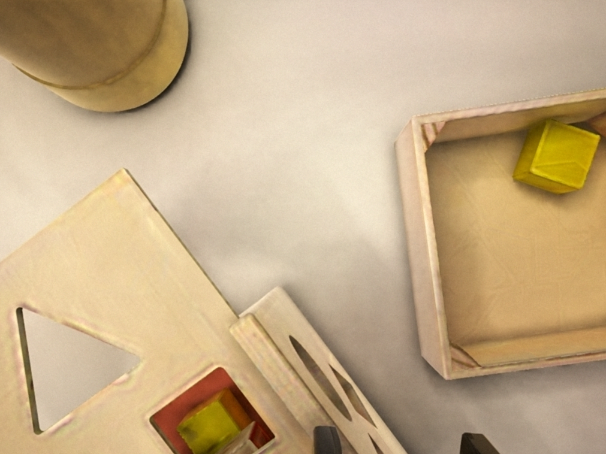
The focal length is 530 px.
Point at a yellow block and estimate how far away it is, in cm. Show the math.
Location: (560, 150)
Edge pixels: (523, 145), (589, 168)
Span in the image = sqrt((589 - 523)**2 + (168 - 145)**2) = 70 px
True span ~ 3.9 cm
Depth = focal length * true span / span in the image = 530 * 3.9 / 70 = 29.5 cm
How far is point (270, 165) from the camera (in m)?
0.317
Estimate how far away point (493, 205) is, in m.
0.313
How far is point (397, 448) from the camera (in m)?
0.299
